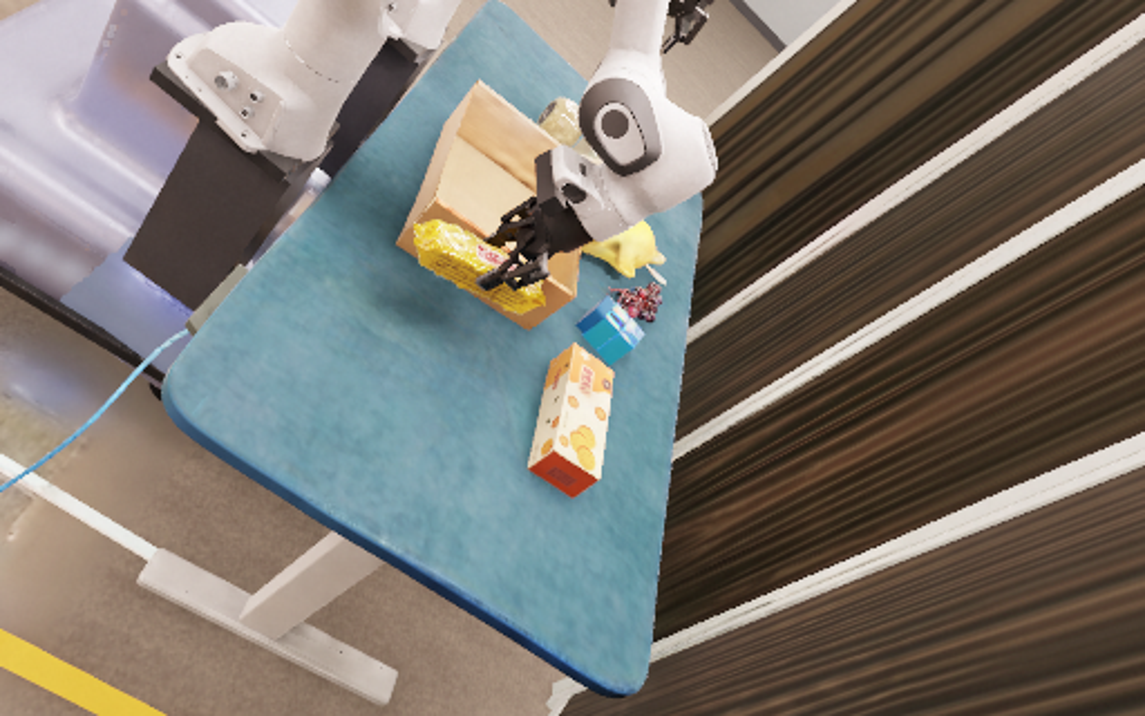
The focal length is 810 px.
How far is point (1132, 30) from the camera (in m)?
1.667
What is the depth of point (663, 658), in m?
1.643
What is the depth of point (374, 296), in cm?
111.1
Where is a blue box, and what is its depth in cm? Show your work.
Location: (613, 338)
Edge pixels: (590, 311), (630, 350)
Apparent size = √((630 − 590)² + (350 − 311)²) = 56 px
Actual size ≈ 9.6 cm
Depth = focal length × actual size ÷ apparent size = 810 × 9.6 ÷ 56 = 138.9 cm
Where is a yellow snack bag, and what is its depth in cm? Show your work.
Location: (441, 253)
Edge pixels: (465, 288), (489, 246)
Apparent size = √((489 − 465)² + (288 − 246)²) = 48 px
Actual size ≈ 6.6 cm
Depth = focal length × actual size ÷ apparent size = 810 × 6.6 ÷ 48 = 111.4 cm
